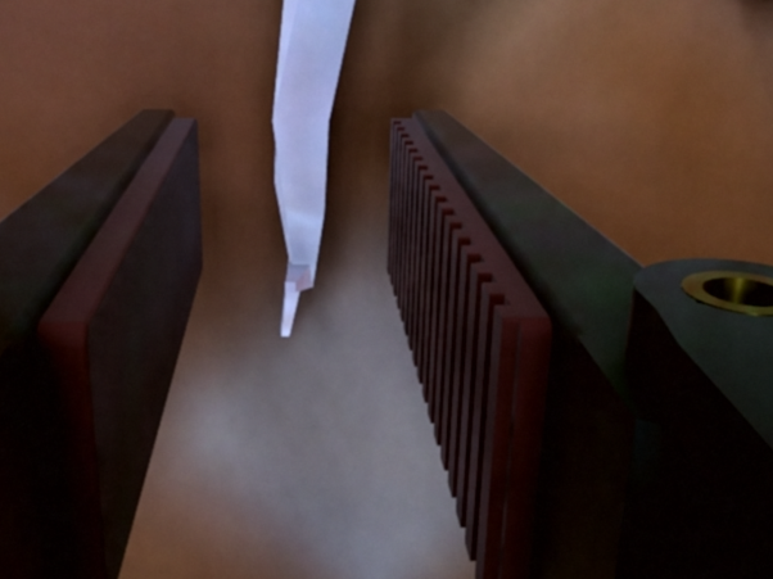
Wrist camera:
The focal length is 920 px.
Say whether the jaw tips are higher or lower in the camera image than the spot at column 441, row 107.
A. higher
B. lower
B.

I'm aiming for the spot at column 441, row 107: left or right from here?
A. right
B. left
A.

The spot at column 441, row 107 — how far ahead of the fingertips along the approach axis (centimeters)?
1.9 centimeters

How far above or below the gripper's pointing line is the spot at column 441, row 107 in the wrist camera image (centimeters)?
Up 0.9 centimeters

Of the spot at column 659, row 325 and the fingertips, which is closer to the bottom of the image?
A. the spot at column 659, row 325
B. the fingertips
A.

